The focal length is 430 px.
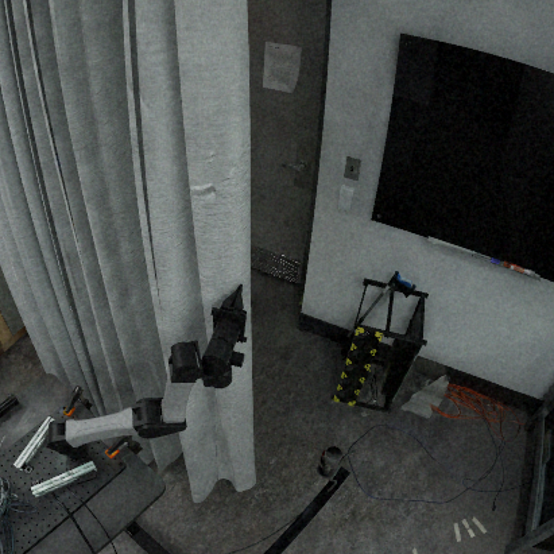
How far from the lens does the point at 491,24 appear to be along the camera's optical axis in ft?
4.244

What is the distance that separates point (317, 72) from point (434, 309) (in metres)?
1.412

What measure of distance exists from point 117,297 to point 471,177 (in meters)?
1.475

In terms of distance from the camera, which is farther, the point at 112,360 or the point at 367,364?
the point at 367,364

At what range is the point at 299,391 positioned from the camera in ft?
8.010

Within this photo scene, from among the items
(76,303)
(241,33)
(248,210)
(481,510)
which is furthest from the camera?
(481,510)

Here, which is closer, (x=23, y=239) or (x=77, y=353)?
(x=23, y=239)

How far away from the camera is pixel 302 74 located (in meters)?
2.152

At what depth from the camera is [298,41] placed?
203.8 cm

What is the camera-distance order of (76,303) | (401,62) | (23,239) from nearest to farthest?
(23,239)
(76,303)
(401,62)

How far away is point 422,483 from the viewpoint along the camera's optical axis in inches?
79.98

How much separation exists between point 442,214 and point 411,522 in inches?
59.27

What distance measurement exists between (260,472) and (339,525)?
0.487 m

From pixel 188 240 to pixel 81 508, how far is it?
79.1cm

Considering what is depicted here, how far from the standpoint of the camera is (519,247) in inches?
69.64

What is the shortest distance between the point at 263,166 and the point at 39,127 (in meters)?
1.780

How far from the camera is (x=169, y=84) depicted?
29.21 inches

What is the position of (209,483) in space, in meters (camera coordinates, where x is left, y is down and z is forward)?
(0.295, 0.973, 1.844)

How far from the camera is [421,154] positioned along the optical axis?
1.721 meters

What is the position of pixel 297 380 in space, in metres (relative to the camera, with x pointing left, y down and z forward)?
(-0.126, 0.613, 2.497)

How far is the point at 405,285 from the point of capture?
2133mm

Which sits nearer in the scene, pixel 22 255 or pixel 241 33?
pixel 241 33

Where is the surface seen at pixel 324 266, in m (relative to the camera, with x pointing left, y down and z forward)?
(-0.264, -0.059, 2.390)
